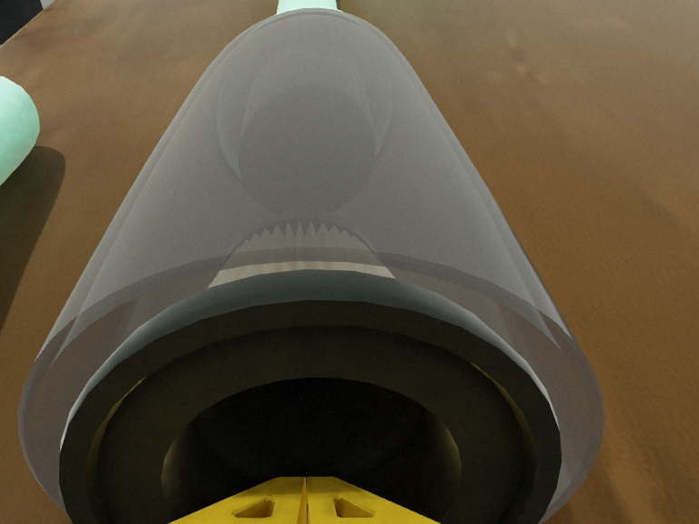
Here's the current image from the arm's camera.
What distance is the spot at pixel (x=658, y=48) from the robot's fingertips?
approximately 12.8 inches
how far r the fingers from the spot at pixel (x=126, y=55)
approximately 12.6 inches
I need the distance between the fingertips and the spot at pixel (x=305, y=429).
approximately 0.8 inches
